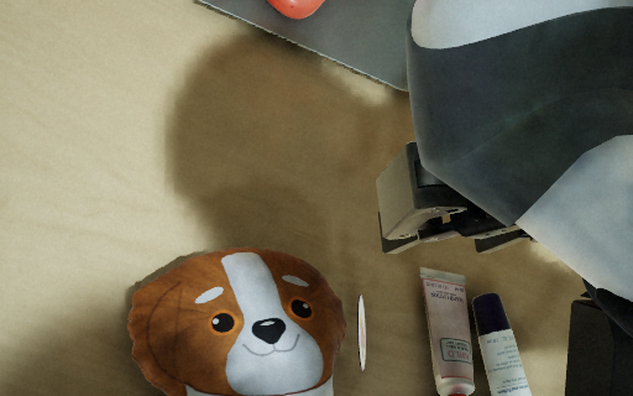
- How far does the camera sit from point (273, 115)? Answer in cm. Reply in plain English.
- The depth is 60.5 cm.
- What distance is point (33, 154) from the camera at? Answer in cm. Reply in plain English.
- 53.2 cm.
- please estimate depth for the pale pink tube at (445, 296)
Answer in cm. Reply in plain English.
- That's 60.4 cm.
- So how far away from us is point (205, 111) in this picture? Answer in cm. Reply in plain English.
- Around 58.5 cm.
